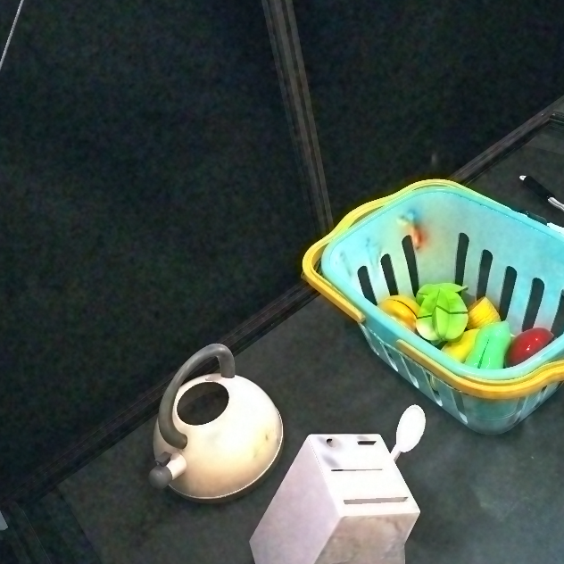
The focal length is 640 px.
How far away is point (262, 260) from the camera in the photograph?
2.377 ft

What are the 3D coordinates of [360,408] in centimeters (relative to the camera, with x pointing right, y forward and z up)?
(7.8, 63.9, -12.6)

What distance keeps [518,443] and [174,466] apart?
308 mm

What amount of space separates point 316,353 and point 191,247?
7.11 inches

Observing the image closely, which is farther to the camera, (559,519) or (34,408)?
(34,408)

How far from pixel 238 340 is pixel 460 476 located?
27.8 centimetres

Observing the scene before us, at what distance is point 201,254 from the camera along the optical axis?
26.16 inches

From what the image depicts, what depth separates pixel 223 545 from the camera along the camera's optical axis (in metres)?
0.559

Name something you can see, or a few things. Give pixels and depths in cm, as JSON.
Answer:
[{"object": "toy pea pod", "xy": [497, 335], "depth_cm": 59.9}, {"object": "green toy produce", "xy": [441, 332], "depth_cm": 61.9}, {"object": "toy kettle", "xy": [205, 439], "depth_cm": 56.8}, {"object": "toy spoon", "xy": [410, 426], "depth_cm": 47.0}, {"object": "toy basket", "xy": [531, 239], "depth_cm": 60.0}]

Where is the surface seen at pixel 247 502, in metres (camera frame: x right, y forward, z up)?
(-0.031, 0.586, -0.202)

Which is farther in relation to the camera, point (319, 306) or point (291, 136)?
point (319, 306)

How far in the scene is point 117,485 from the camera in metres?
0.628

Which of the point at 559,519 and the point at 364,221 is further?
the point at 364,221

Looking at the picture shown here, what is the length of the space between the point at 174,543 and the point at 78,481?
0.433 feet

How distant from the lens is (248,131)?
25.01 inches

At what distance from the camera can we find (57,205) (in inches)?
21.37

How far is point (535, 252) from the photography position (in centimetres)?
60.1

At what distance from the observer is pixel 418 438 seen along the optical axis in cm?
45.8
